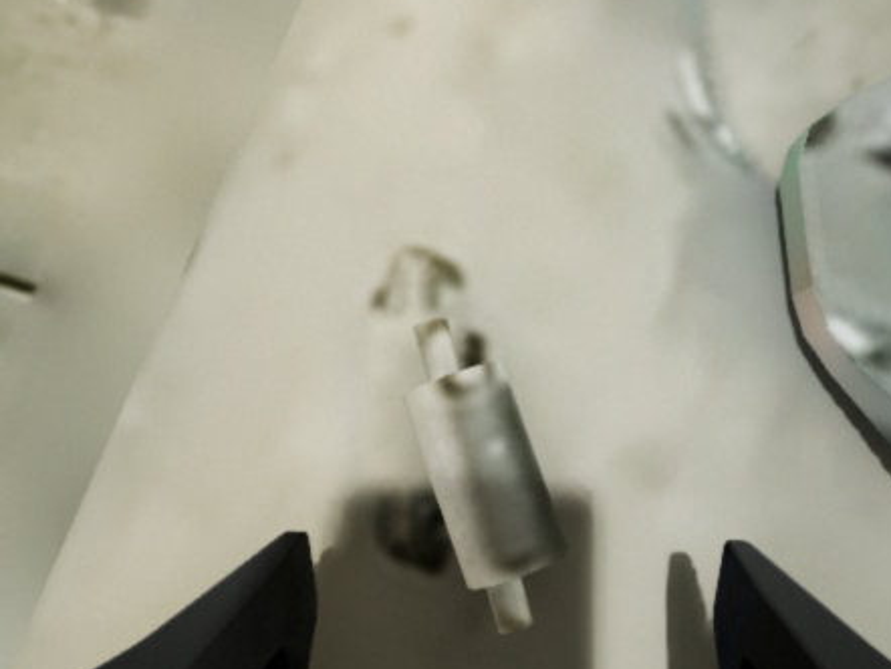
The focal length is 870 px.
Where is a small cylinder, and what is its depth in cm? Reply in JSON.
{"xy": [482, 448], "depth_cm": 13.1}
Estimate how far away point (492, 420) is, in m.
0.13
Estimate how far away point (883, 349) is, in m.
0.13
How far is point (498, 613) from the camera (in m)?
0.14
